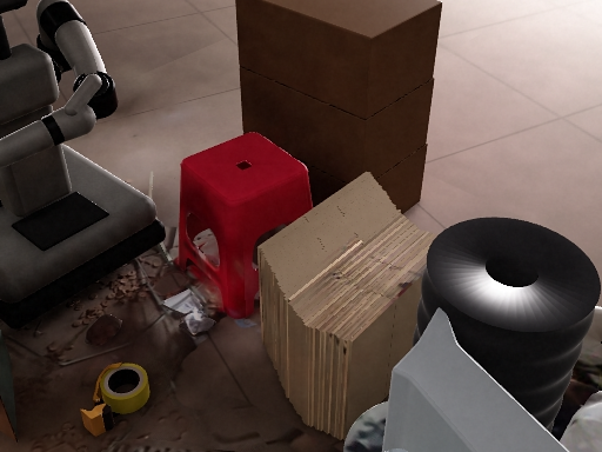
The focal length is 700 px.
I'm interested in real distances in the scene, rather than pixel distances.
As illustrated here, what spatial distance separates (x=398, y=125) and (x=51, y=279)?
3.239ft

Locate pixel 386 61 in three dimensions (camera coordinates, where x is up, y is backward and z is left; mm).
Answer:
(404, -1737, -210)

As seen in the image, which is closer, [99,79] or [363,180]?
[99,79]

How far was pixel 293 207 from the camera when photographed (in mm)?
1788

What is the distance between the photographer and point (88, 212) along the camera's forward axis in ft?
6.063

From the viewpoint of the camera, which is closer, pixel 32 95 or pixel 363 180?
pixel 32 95

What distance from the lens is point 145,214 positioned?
1900mm

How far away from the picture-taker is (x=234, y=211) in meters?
1.673

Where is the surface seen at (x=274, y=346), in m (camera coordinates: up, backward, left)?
(-0.284, -1.661, 0.062)

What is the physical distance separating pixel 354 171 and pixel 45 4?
861 millimetres

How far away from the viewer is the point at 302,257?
1549 mm

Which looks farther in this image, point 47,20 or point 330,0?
point 330,0

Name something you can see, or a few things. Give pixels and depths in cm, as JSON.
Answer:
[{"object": "yellow tape dispenser", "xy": [132, 400], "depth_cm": 158.8}, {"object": "low red plastic stool", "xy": [241, 194], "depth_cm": 168.1}, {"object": "crumpled white scrap", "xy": [186, 299], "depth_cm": 189.5}]

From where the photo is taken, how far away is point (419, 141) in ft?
6.753

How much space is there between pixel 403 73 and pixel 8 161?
982 mm

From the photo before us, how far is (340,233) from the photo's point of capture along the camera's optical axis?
1.613 metres

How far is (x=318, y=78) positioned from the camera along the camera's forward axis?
1823mm

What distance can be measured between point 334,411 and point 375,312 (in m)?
0.254
